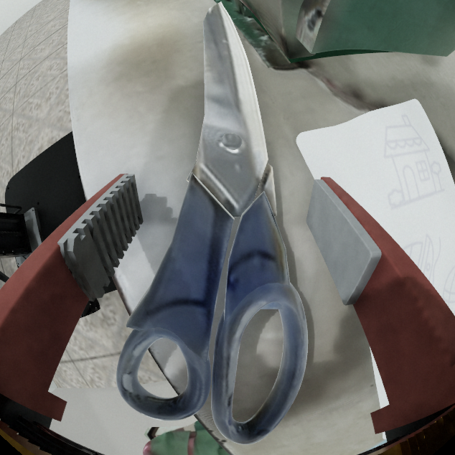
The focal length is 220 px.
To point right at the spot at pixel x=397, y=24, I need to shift 3.2 inches right and 3.3 inches up.
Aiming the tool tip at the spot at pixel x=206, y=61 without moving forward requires 0.3 inches left and 2.0 inches up.
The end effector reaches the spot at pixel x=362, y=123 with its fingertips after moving 2.5 inches right, 1.1 inches up and 1.0 inches forward.
